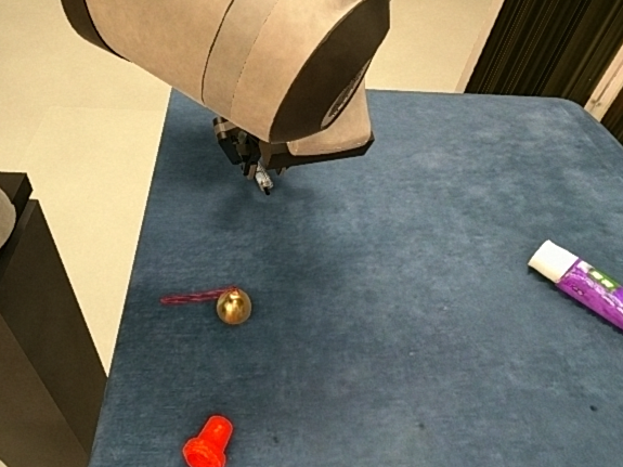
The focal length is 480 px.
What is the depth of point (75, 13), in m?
0.27
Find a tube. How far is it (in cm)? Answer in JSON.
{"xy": [602, 299], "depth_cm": 45.7}
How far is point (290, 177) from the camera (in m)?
0.59
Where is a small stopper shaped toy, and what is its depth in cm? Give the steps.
Location: (211, 453)
Edges: (199, 434), (225, 458)
Size in pixels = sqrt((225 - 199)**2 + (458 - 434)**2) = 35 px
True size ~ 2.5 cm
Depth = focal length * true size / size in pixels = 480 * 2.5 / 35 = 34.3 cm
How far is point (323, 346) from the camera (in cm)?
42.9
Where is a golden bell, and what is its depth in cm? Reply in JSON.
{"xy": [230, 309], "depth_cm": 42.9}
